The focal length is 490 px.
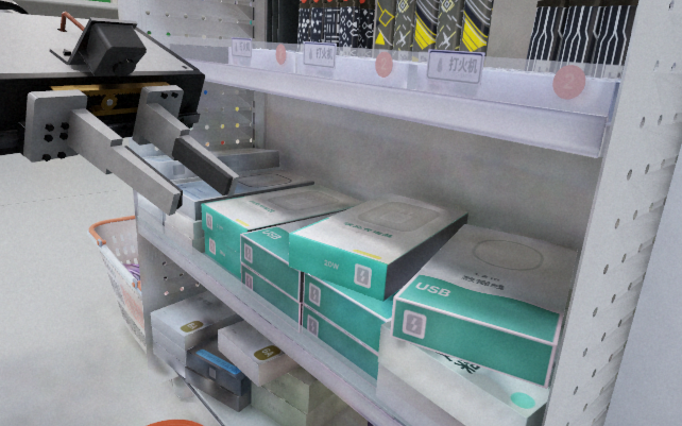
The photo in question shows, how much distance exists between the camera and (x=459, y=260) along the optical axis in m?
0.373

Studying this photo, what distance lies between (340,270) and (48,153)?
0.694 ft

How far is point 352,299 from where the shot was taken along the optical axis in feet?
1.213

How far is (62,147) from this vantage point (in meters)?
0.270

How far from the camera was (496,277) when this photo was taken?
1.139ft

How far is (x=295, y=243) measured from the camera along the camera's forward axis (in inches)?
16.00

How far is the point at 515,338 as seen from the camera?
10.99 inches

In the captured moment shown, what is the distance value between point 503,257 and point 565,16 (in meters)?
0.182

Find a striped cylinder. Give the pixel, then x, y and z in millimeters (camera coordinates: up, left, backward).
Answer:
[574,37], at (103, -137, -280)

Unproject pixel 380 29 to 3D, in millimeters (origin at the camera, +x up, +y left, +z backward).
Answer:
(148, -32, -389)

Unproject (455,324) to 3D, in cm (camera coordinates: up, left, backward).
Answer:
(-6.8, -7.0, -29.6)

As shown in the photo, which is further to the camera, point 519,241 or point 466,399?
point 519,241

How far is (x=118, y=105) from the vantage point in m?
0.297

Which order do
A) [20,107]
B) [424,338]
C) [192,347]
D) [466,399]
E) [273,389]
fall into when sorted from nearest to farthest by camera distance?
[20,107]
[466,399]
[424,338]
[273,389]
[192,347]

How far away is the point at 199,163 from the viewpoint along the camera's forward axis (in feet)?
0.926

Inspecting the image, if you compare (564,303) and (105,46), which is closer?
(105,46)

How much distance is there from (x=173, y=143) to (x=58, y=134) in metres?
0.058

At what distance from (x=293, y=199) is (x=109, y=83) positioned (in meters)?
0.321
